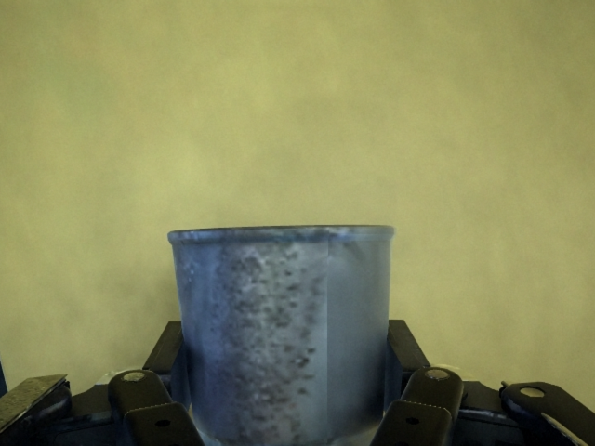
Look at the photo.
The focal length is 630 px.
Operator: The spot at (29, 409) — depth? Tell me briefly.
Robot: Somewhere near 5 inches.
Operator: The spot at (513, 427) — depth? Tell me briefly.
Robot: Somewhere near 5 inches.
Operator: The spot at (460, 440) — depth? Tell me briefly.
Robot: Somewhere near 6 inches.
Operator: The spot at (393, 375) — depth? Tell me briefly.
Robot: Somewhere near 6 inches.
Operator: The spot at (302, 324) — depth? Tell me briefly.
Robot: Somewhere near 6 inches.
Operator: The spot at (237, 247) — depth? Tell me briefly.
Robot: Somewhere near 6 inches.
